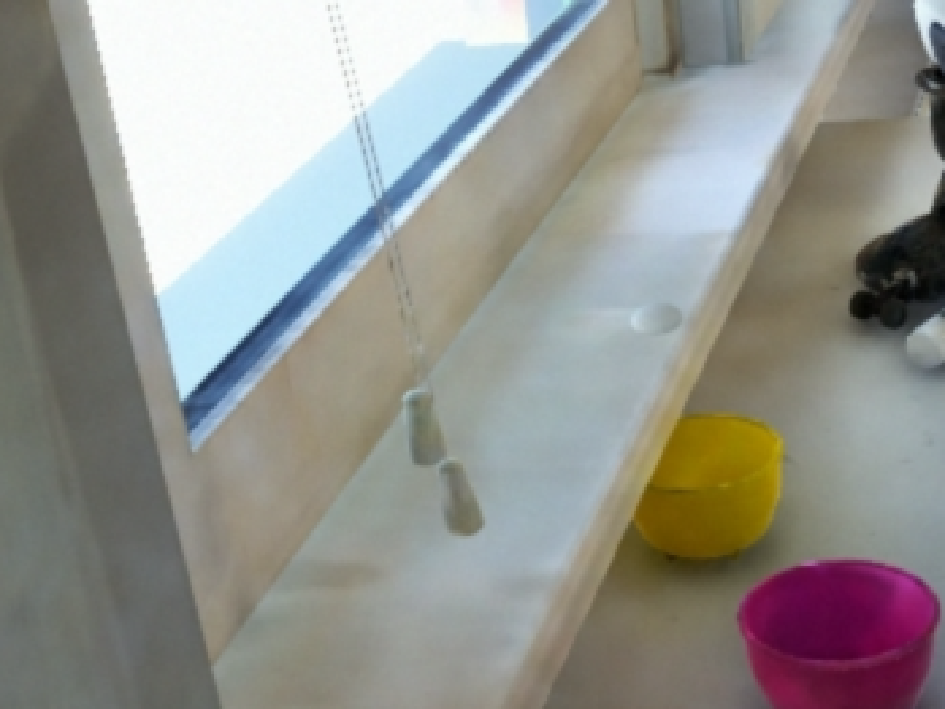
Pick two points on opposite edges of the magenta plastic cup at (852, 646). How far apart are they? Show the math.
Real span ≈ 5.6 cm
Edges: (753, 674), (936, 623)
Apparent span = √((936 - 753)² + (674 - 623)²) = 190 px
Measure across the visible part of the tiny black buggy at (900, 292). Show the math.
Real span ≈ 3.5 cm
Edges: (865, 319), (931, 270)
Apparent span = √((931 - 865)² + (319 - 270)²) = 82 px
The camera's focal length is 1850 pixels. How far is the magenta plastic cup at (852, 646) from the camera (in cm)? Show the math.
Distance = focal length · real span / apparent span = 1850 · 5.6 / 190 = 54.5 cm
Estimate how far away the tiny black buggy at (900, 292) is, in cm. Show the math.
Distance = focal length · real span / apparent span = 1850 · 3.5 / 82 = 79.0 cm
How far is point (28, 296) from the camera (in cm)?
33.5
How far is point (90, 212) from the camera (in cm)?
35.4
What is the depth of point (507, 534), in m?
0.556
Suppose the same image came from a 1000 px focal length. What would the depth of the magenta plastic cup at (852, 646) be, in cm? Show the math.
Distance = focal length · real span / apparent span = 1000 · 5.6 / 190 = 29.5 cm
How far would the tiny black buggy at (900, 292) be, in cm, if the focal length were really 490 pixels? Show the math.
Distance = focal length · real span / apparent span = 490 · 3.5 / 82 = 20.9 cm
